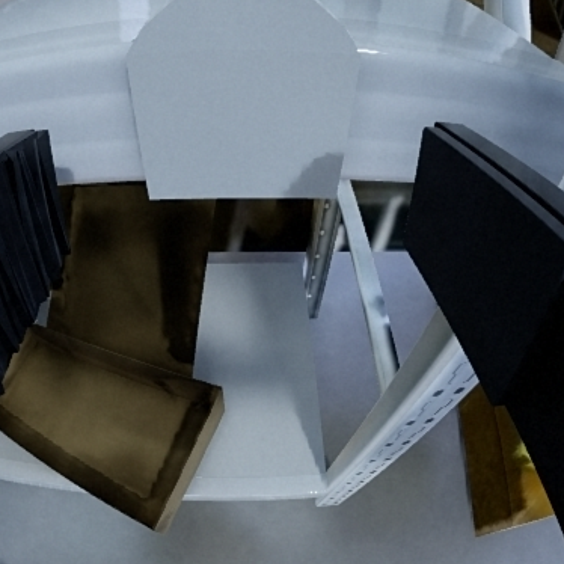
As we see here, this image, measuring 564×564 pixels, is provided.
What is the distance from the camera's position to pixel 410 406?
0.963ft

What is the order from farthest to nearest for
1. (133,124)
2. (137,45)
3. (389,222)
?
1. (389,222)
2. (133,124)
3. (137,45)

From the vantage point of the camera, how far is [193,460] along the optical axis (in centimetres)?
54.0

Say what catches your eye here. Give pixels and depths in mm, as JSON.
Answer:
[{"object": "small white block", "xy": [229, 68], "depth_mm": 96}]

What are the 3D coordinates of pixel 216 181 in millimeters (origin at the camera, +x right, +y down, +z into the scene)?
(-20, -31, 125)

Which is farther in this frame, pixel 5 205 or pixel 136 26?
pixel 136 26

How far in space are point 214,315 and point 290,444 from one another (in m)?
0.27

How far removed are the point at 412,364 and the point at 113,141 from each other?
25.2 centimetres

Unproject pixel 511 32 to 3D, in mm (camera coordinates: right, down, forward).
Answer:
(104, -109, 145)

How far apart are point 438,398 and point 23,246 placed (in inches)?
11.28

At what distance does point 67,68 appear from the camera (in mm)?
93

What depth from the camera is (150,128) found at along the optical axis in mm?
108

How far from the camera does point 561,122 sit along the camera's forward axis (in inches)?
4.59

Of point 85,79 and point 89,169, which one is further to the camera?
point 89,169

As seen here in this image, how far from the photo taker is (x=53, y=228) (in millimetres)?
76

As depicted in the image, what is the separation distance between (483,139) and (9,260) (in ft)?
0.28

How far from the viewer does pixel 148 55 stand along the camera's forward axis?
91mm

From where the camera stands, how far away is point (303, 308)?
78.2 cm
